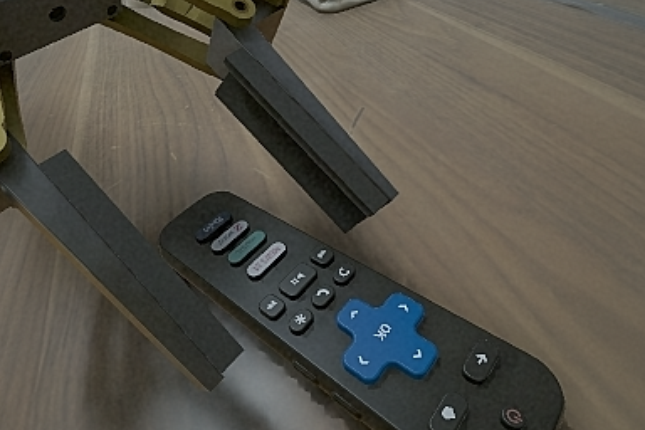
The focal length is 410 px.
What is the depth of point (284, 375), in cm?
13.4
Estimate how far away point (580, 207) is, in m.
0.162
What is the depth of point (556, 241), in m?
0.153
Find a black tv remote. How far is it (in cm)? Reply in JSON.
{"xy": [378, 353], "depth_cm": 11.2}
